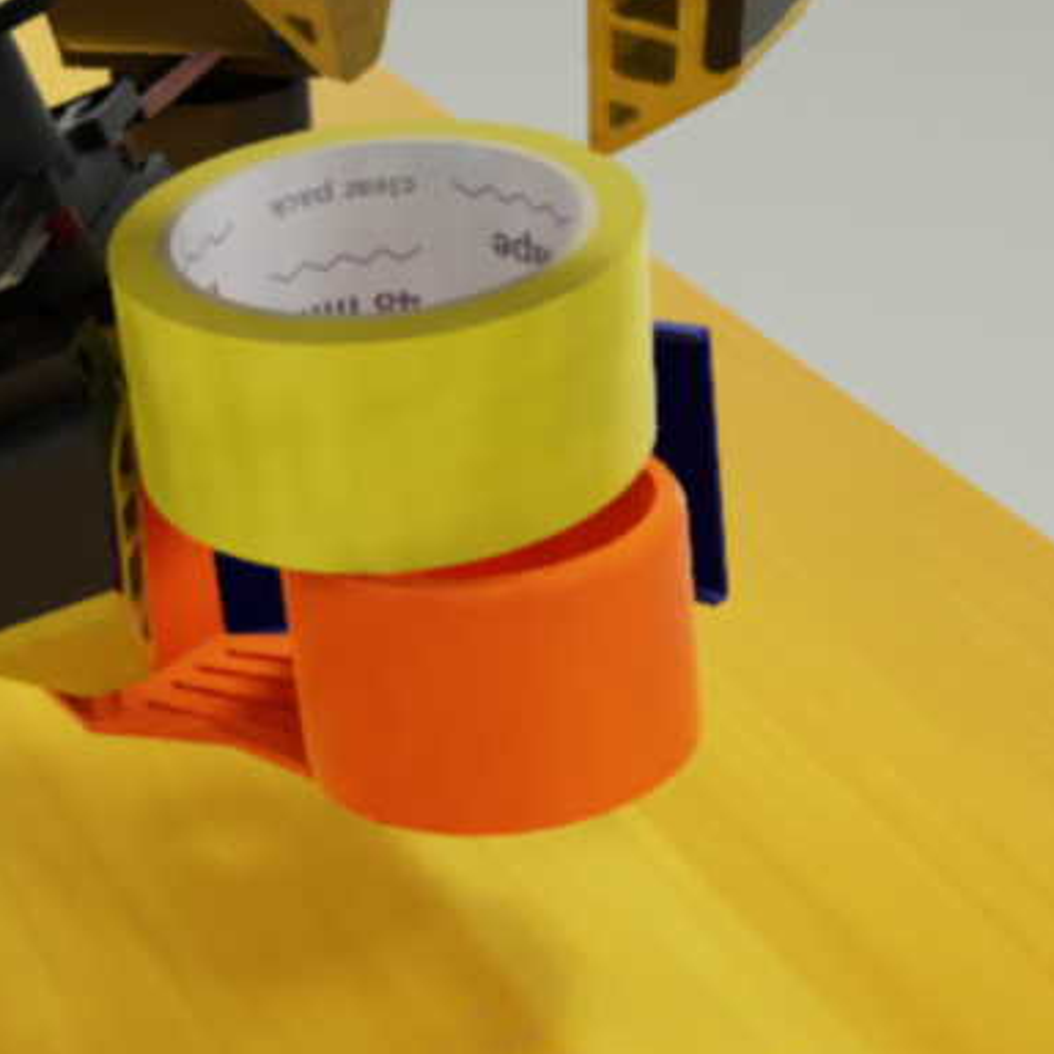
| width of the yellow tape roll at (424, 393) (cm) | 9.4 |
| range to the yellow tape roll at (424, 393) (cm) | 41.7 |
